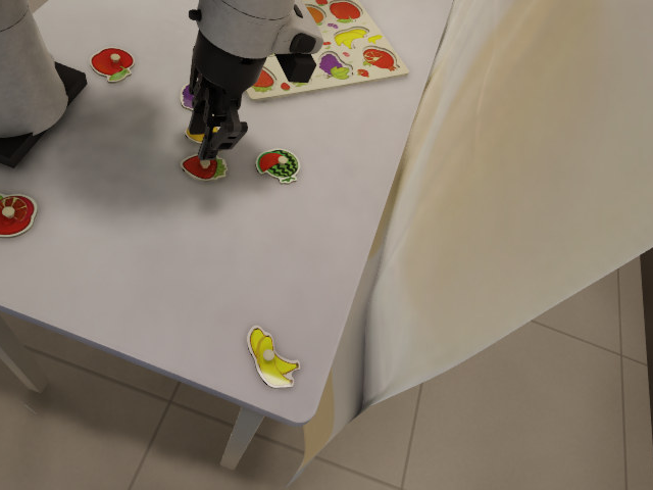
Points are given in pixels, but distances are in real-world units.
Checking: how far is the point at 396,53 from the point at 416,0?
approx 194 millimeters
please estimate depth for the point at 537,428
The depth is 1422 millimeters.
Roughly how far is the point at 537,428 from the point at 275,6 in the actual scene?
The distance is about 1343 millimeters.
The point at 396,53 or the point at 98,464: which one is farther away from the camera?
My answer is the point at 98,464.
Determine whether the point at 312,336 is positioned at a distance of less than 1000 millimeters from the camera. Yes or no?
Yes.
